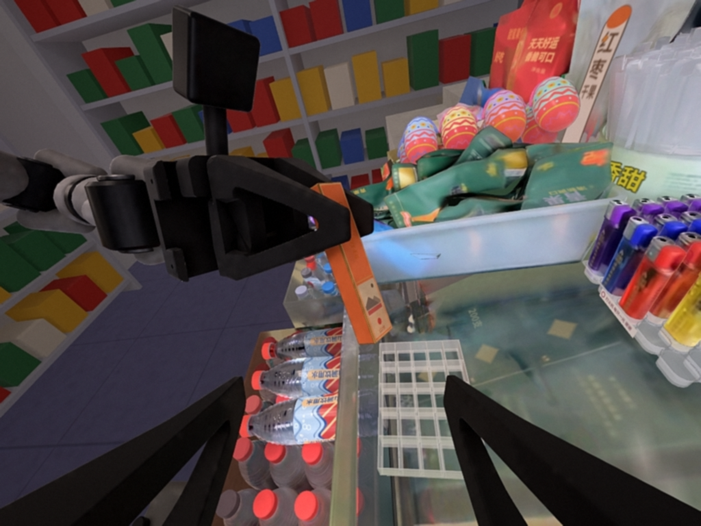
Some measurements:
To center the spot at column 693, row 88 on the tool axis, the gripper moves 26.3 cm to the right and 13.7 cm up.
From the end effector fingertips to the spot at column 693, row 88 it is 33.2 cm.
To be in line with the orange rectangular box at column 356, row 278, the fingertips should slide 0.5 cm to the right.
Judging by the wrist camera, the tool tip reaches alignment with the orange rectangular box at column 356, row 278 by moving up.
